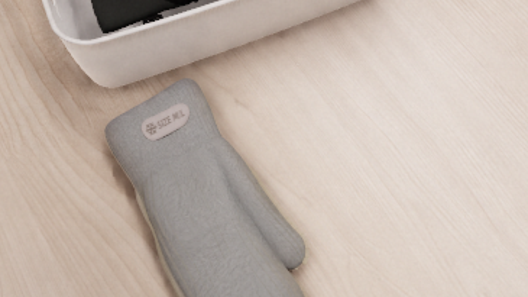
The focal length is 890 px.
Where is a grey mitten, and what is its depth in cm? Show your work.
Pixel: (232, 265)
Opposite edges: (156, 247), (268, 191)
Apparent span = sqrt((268 - 156)^2 + (247 - 191)^2) = 125 px
Physical span: about 8.9 cm
Depth = focal length * physical span / apparent span = 890 * 8.9 / 125 = 63.4 cm
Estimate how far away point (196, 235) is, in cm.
62.1
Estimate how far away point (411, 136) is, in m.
0.675
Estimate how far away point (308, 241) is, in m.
0.645
